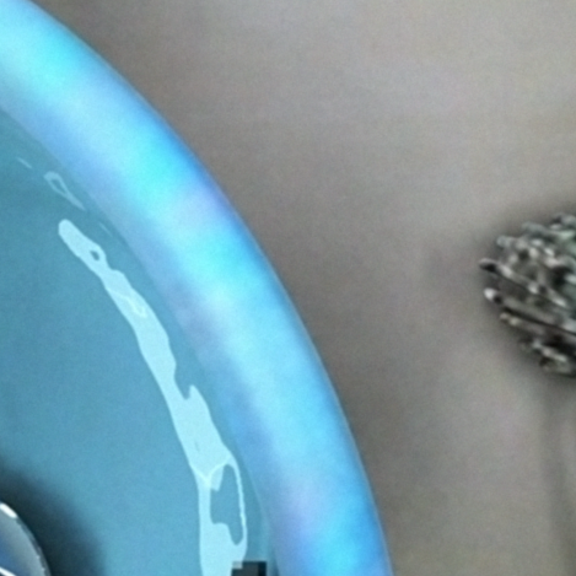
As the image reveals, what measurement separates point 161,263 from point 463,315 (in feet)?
0.56

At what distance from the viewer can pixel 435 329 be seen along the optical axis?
224mm

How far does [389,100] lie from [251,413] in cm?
17.9

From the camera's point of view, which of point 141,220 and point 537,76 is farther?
point 537,76

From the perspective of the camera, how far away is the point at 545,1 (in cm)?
21.2

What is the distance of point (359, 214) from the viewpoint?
226mm

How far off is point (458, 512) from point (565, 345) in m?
0.08

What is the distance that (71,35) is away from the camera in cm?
7.6

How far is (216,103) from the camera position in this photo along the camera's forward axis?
0.23 m

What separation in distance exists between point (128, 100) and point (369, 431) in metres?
0.18

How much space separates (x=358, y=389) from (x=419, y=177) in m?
0.08

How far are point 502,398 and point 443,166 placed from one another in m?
0.09

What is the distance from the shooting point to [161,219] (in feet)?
0.23

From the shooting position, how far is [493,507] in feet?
0.73

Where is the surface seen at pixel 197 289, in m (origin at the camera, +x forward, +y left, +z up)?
(0.071, 0.011, 0.000)

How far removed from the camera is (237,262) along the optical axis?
0.234 ft

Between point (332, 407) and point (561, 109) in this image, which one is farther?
point (561, 109)

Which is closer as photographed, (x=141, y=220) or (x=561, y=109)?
(x=141, y=220)

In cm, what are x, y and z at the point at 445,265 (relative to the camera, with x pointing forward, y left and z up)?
(22.2, -5.8, 0.8)

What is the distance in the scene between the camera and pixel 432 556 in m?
0.23

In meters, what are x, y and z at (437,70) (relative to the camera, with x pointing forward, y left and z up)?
(0.219, -0.055, 0.080)
